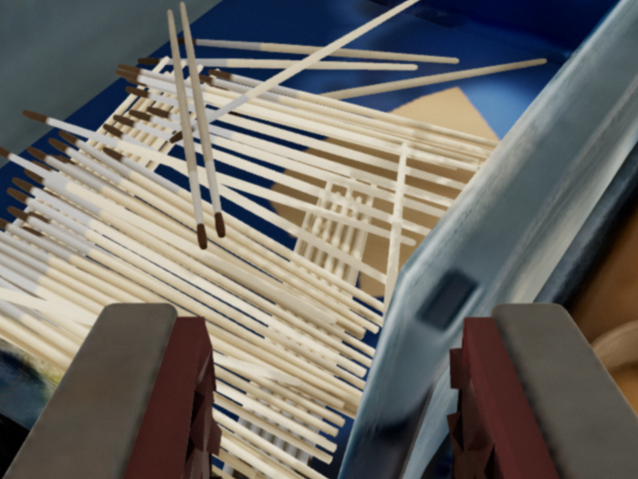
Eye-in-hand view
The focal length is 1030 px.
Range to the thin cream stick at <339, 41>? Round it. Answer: 56 cm
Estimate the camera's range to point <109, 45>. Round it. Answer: 57 cm
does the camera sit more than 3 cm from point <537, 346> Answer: yes
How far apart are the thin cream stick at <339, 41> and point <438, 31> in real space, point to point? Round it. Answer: 8 cm
